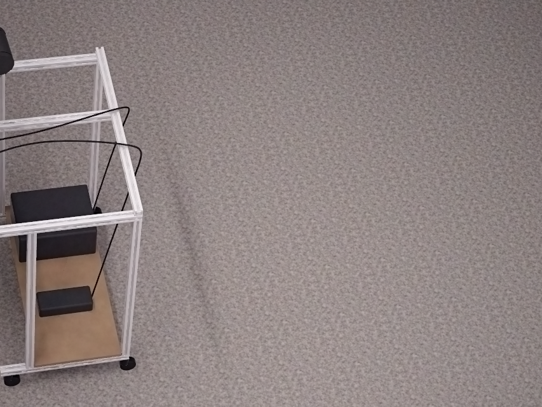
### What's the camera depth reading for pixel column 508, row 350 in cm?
Approximately 502 centimeters.

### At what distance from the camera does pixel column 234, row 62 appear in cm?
Approximately 555 centimeters.

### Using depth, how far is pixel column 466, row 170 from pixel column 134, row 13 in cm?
Approximately 111 centimeters.

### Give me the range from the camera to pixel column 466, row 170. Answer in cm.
Approximately 540 centimeters.

